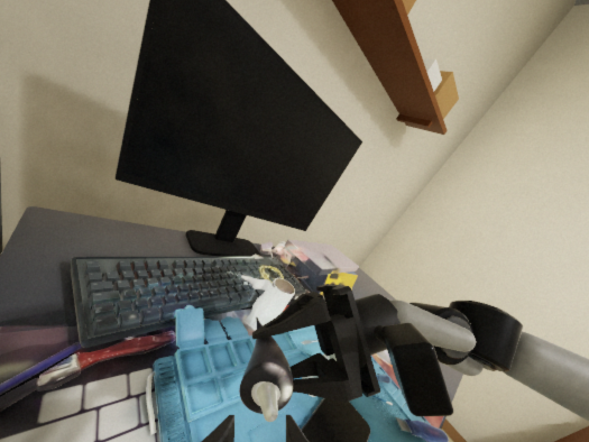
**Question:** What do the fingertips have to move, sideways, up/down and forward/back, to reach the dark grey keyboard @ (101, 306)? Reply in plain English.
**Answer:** My fingers reach the dark grey keyboard @ (101, 306) once I move 21 cm to the left, 4 cm up and 13 cm forward.

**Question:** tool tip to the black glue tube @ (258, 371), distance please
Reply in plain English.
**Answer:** The distance from the fingertips to the black glue tube @ (258, 371) is 3 cm.

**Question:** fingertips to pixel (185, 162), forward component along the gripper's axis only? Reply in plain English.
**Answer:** In the gripper's forward direction, the gap from the tips to pixel (185, 162) measures 29 cm.

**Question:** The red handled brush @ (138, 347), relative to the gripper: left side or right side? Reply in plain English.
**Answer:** The red handled brush is positioned to the gripper's left.

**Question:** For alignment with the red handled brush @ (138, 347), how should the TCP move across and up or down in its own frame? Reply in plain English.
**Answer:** The alignment correction needed for the red handled brush @ (138, 347) in the gripper's own frame is 17 cm to the left and 2 cm down.

